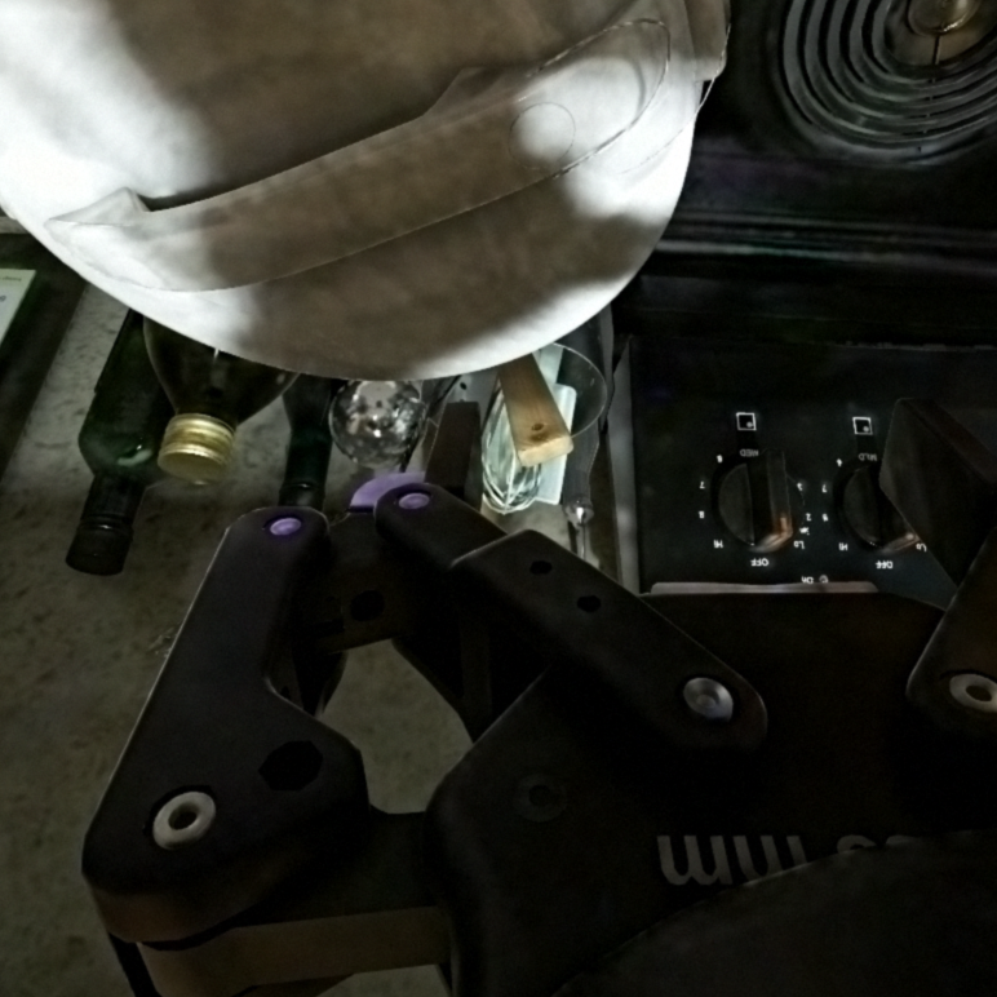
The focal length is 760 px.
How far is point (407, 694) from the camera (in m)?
0.474
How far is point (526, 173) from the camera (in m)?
0.239
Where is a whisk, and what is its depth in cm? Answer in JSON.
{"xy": [536, 473], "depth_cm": 47.4}
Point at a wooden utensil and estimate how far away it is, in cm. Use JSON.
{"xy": [539, 430], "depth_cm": 35.9}
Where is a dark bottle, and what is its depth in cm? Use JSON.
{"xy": [16, 332], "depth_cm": 53.7}
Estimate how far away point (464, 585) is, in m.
0.096
